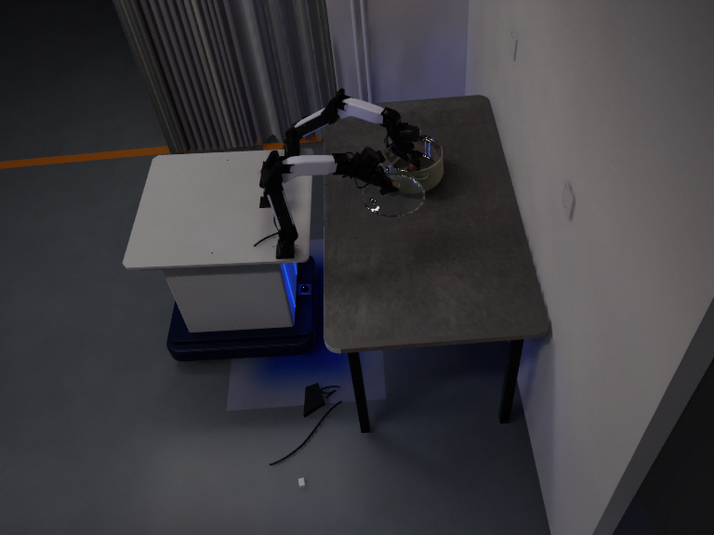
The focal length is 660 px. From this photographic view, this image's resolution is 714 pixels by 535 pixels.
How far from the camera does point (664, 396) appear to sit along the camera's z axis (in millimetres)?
1354

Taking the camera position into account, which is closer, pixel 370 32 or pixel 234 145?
pixel 370 32

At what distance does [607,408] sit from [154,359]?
7.227 ft

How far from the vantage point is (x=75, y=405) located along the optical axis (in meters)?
3.074

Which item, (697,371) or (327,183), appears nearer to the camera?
(697,371)

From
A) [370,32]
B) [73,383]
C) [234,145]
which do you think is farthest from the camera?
[234,145]

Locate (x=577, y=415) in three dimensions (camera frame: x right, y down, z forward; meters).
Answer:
(0.666, 0.448, 2.006)

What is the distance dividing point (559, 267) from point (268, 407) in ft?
4.933

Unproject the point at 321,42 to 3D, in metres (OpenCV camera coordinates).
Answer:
(-0.199, -1.256, 3.704)

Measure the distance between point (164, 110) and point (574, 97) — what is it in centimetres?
280.8

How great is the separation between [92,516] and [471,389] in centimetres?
167.7

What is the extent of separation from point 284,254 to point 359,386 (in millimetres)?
586

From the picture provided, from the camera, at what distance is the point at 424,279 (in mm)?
2413

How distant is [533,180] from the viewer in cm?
234.7

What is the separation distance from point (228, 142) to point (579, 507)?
2.983 m

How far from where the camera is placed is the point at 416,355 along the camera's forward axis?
3.094 meters

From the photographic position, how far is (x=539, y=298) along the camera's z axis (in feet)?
7.582

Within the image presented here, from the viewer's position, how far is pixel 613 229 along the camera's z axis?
5.144 feet

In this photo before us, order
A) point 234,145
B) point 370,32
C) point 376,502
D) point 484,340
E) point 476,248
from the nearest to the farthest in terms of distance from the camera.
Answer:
point 484,340
point 476,248
point 376,502
point 370,32
point 234,145

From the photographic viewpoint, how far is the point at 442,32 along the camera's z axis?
360.7 centimetres

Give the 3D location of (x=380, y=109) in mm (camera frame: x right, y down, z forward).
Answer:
(90, -605, 2536)

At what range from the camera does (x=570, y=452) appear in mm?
2130

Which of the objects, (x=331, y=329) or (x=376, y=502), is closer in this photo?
(x=331, y=329)
